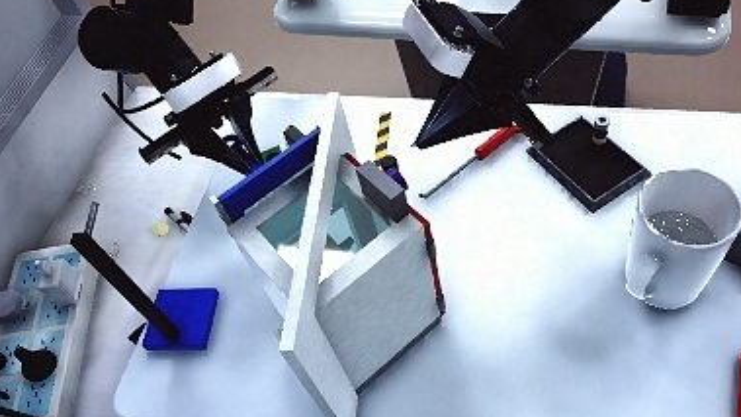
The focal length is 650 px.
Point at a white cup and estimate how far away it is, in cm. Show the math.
Pixel: (671, 233)
Endpoints: (637, 297), (711, 174)
Apparent size = √((711 - 637)² + (297 - 174)²) = 144 px
Real size ≈ 12.6 cm
Distance from the camera = focal length · real size / apparent size = 650 · 12.6 / 144 = 56.9 cm
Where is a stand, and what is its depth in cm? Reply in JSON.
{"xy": [182, 320], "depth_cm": 68.0}
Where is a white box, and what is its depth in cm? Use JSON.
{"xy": [352, 308], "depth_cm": 51.5}
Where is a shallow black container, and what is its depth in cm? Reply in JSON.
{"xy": [589, 169], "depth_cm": 73.0}
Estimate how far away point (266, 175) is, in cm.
53.6
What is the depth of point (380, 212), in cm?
52.6
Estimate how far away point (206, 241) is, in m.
0.752
